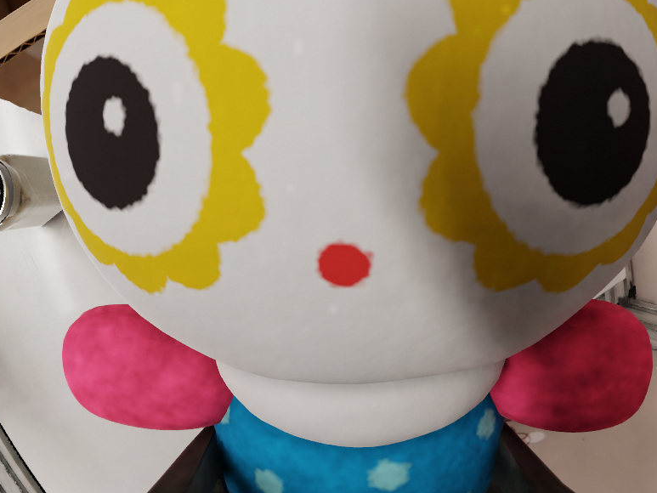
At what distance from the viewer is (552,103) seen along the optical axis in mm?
35

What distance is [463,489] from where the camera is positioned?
7.5cm

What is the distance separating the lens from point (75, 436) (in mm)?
324

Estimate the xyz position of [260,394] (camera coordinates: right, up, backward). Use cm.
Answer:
(-1.1, -2.4, -6.6)

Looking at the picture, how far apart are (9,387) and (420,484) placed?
394mm

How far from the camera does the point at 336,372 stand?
57 millimetres

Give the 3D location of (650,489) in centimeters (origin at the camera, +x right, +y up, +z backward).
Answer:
(25.7, -20.3, -24.2)

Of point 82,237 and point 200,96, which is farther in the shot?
point 82,237

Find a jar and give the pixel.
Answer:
[29, 208]

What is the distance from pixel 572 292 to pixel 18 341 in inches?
15.81

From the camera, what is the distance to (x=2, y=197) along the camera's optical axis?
0.20 metres

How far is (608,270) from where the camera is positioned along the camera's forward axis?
51 mm

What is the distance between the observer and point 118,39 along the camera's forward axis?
3.8 centimetres

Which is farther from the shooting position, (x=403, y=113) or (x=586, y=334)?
(x=586, y=334)

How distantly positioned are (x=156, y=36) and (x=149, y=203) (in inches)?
0.69

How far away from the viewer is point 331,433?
6.4 centimetres

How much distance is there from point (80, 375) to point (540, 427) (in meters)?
0.09

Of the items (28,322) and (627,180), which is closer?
(627,180)
